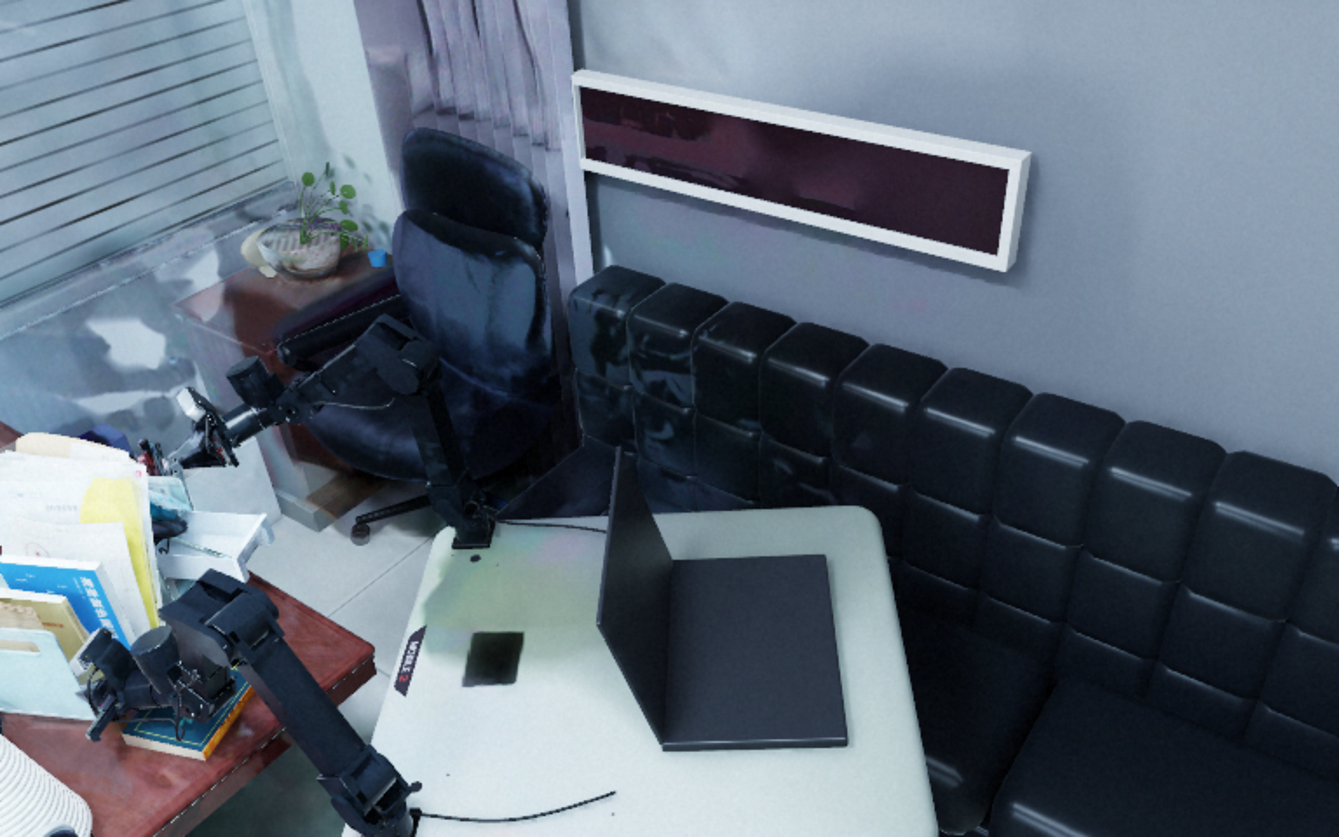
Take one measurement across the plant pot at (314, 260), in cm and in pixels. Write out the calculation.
True size: about 26.9 cm
Opposite edges: (275, 270), (348, 211)
Size in the image = sqrt((348 - 275)^2 + (270 - 211)^2) = 94 px
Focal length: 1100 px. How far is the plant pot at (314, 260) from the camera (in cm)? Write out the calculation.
Distance from the camera = focal length * true size / size in the image = 1100 * 26.9 / 94 = 314.8 cm
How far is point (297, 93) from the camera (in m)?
3.12
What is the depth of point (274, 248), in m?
3.08
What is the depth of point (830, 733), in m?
1.52
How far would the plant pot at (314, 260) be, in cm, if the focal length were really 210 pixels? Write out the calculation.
Distance from the camera = focal length * true size / size in the image = 210 * 26.9 / 94 = 60.1 cm
